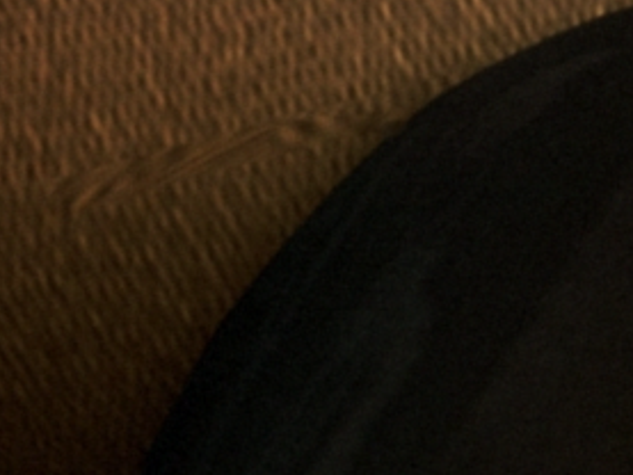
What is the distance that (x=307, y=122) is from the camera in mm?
572

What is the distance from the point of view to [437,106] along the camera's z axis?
561 millimetres

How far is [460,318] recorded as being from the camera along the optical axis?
0.44m

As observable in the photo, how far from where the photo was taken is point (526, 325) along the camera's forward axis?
43.4cm

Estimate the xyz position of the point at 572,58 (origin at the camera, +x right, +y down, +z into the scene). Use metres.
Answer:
(0.050, -0.035, 0.514)

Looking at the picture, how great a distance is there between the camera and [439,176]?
51.3 centimetres

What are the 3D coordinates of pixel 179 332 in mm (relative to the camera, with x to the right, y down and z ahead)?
(-30, 21, 579)

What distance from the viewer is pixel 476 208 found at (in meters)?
0.48

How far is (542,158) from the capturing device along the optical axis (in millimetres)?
480

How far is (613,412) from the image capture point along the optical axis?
41.8cm

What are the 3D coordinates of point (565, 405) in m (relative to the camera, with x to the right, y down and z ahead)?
(0.040, 0.027, 0.418)

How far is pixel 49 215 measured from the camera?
566mm
